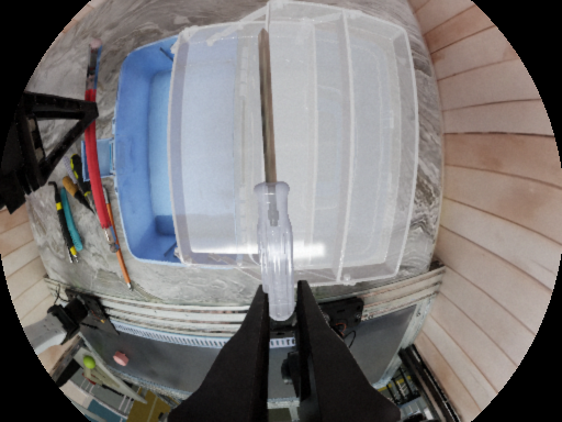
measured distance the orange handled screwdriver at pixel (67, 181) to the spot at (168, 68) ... 0.289m.
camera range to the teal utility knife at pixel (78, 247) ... 0.247m.
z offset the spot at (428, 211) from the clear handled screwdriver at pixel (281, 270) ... 0.193m.
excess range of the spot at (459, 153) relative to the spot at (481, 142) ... 0.060m.
